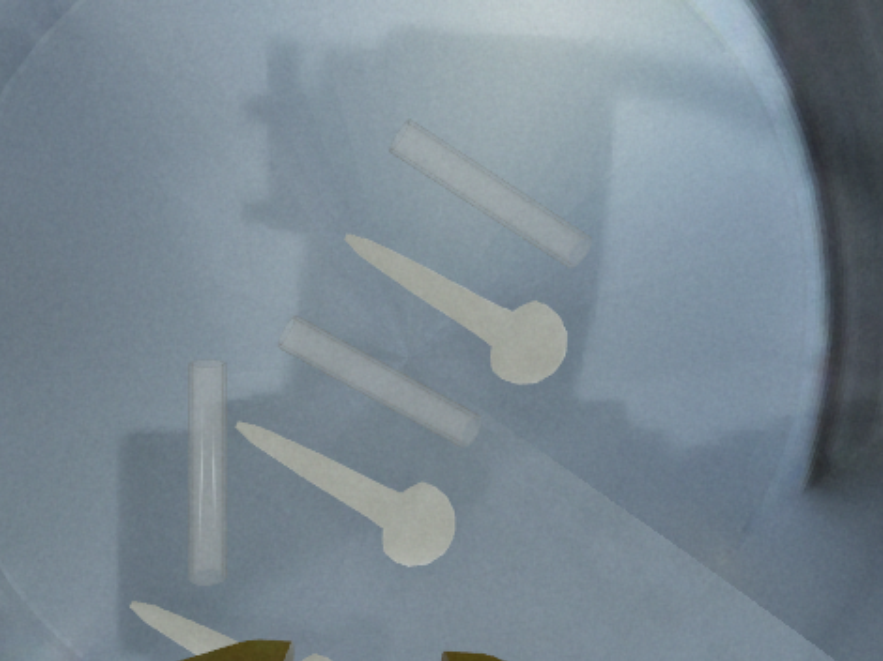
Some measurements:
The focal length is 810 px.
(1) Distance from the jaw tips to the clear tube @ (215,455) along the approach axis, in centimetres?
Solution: 5.5 cm
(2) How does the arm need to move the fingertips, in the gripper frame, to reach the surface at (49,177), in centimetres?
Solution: 5.4 cm left, 4.3 cm up and 6.6 cm forward
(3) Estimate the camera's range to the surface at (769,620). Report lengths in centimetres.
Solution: 17.5 cm
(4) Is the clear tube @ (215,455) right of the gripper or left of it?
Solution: left
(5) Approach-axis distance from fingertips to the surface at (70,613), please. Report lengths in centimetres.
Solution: 4.9 cm
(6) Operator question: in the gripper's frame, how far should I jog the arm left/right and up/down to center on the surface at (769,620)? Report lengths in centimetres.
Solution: 8.6 cm right and 5.4 cm down
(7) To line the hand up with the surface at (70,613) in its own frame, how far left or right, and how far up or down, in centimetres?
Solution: 5.6 cm left and 3.5 cm down
